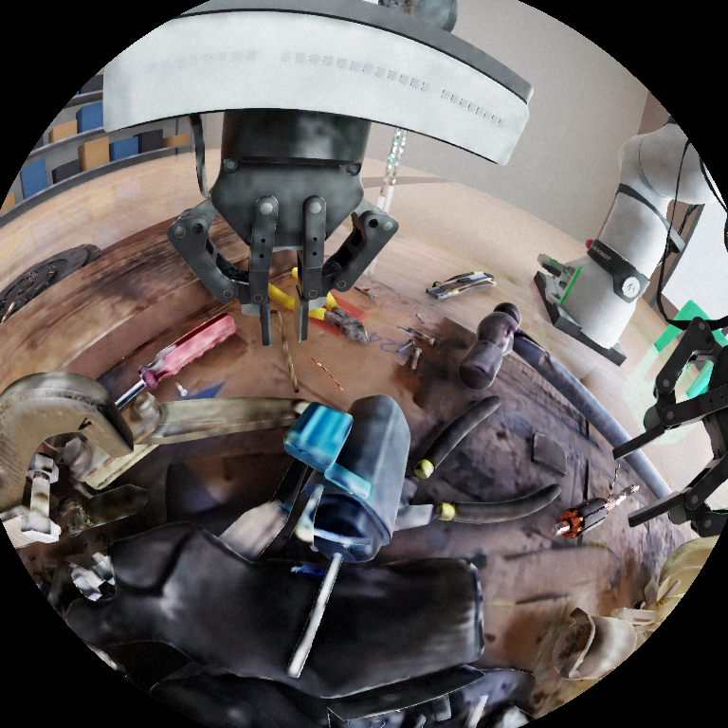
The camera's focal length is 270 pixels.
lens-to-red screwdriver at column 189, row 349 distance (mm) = 162
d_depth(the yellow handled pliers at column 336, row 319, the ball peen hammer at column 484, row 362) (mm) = 36
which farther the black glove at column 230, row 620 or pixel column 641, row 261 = pixel column 641, row 261
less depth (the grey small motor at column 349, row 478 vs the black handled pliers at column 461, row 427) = grey small motor
